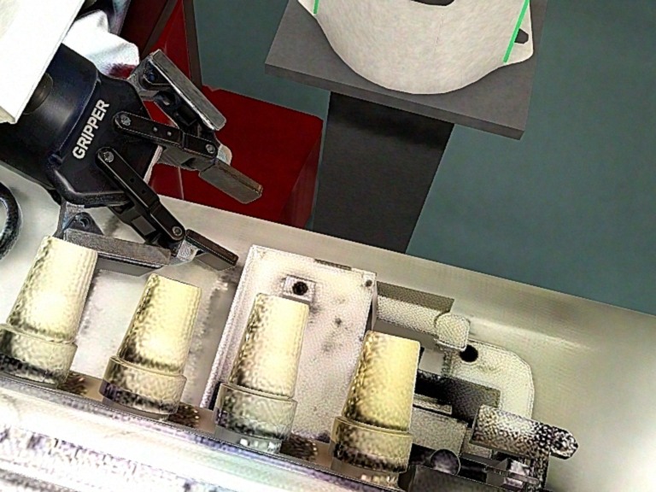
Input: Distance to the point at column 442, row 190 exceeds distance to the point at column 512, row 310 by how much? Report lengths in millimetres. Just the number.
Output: 1001
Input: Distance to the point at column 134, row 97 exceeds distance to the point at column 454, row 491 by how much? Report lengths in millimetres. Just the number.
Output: 217
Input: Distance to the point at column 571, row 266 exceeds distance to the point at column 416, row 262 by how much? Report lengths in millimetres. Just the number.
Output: 929
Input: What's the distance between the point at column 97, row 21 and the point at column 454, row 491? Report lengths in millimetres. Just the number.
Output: 695
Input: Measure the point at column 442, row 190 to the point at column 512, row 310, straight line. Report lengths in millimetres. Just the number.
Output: 1017
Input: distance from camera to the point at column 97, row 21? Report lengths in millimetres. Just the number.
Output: 792
